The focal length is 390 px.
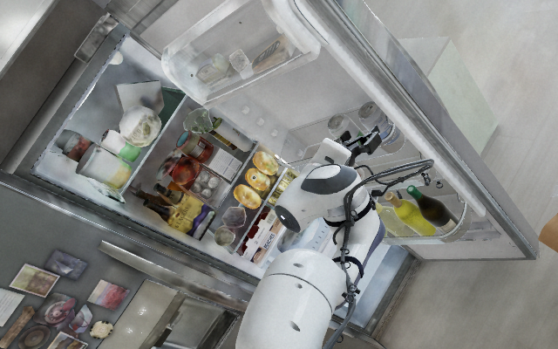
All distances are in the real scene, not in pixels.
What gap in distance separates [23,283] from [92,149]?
17.09 inches

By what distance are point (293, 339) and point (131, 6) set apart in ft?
2.72

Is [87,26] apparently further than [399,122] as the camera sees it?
Yes

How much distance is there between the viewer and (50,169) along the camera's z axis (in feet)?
3.52

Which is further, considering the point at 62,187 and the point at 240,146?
the point at 240,146

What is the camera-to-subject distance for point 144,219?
120.7cm

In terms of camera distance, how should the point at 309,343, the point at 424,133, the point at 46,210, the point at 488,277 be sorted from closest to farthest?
the point at 309,343 → the point at 46,210 → the point at 424,133 → the point at 488,277

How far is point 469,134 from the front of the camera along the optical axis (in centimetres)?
196.2

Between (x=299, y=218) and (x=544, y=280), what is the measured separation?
139.7 centimetres

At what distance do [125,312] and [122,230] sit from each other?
0.23 meters

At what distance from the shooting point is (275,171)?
5.082ft

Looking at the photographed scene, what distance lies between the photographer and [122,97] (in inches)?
51.44

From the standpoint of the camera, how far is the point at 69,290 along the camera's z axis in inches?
39.42

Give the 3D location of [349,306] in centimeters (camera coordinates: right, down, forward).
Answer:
(9.6, 18.1, 53.0)

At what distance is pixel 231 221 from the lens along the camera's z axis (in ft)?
4.90

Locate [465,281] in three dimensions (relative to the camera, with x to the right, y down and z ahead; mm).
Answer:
(862, 495, 1789)

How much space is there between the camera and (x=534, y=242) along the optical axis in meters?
1.53
